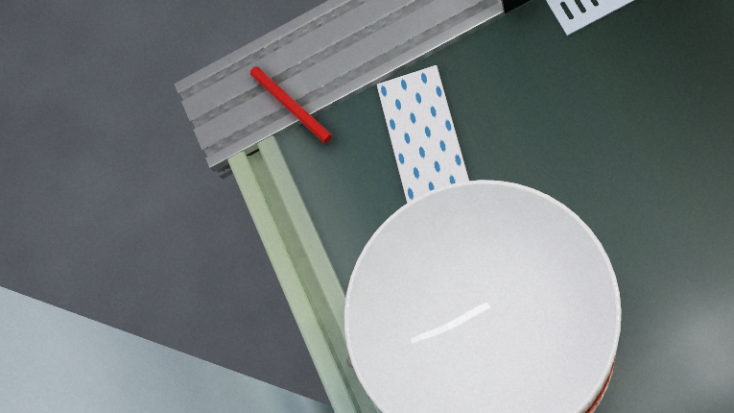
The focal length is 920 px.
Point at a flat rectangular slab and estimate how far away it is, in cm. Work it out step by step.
Location: (425, 97)
Edge pixels: (391, 142), (453, 125)
Size in the image = √((453 - 391)² + (142 - 125)²) = 64 px
Actual size ≈ 5.2 cm
Distance from the camera = focal length · actual size / size in the image = 920 · 5.2 / 64 = 74.8 cm
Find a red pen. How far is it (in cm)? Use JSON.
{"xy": [297, 113], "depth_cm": 76.1}
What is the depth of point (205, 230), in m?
1.612
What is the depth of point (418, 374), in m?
0.567
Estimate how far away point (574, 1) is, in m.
0.748
